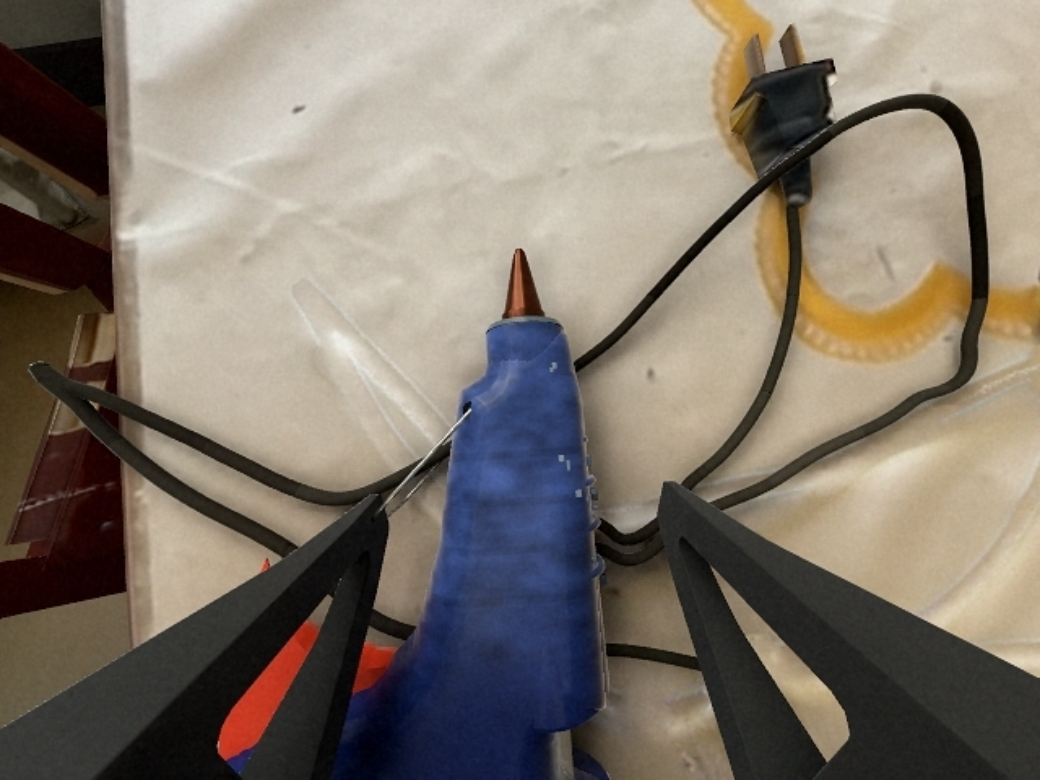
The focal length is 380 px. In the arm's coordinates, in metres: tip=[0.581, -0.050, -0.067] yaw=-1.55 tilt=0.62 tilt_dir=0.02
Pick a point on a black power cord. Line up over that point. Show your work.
Black power cord: at (935, 104)
Spot straight below the gripper: (520, 493)
Offset right in the image ≈ 0.129 m
Offset up in the image ≈ 0.117 m
Image right, in the arm's axes = (cos(yaw), sin(yaw)) = (cos(-1.55), sin(-1.55)) = (0.021, -1.000)
Image up, in the arm's axes = (-sin(yaw), cos(yaw)) = (1.000, 0.021)
Move = offset right · image right + offset up · image up = 0.129 · (0.021, -1.000) + 0.117 · (1.000, 0.021) = (0.120, -0.127) m
New position = tip + move = (0.581, -0.050) + (0.120, -0.127) = (0.701, -0.177) m
Distance to move = √(0.120² + (-0.127)²) = 0.175 m
Lined up already (within 0.02 m)? 0.175 ≥ 0.02, so no
